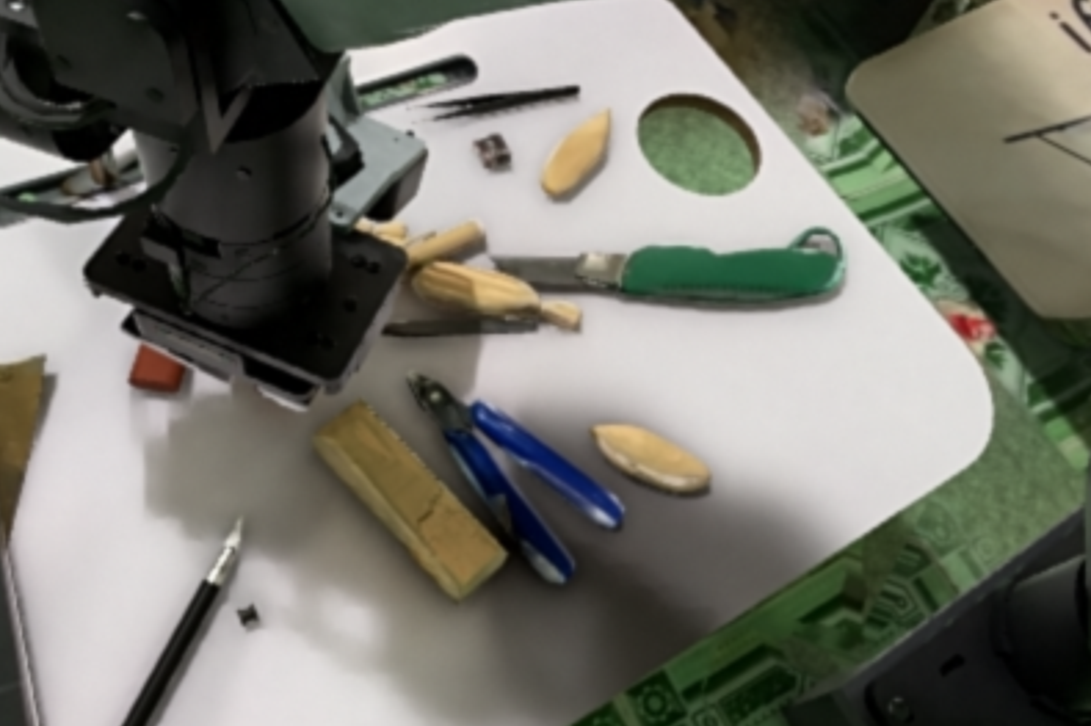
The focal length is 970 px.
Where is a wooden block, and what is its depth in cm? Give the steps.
Position in the image: (415, 514)
Edge pixels: (334, 419), (483, 580)
Apparent size = sqrt((483 - 334)^2 + (580 - 419)^2) = 219 px
True size ≈ 9.7 cm
Distance = focal length * true size / apparent size = 970 * 9.7 / 219 = 43.0 cm
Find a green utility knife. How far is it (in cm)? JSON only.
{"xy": [794, 280], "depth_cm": 54.2}
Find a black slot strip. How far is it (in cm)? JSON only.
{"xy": [379, 92], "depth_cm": 55.7}
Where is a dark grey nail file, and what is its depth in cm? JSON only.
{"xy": [1, 625], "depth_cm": 37.6}
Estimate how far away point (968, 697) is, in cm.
44.5
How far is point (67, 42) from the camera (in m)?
0.215
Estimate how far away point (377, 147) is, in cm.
40.4
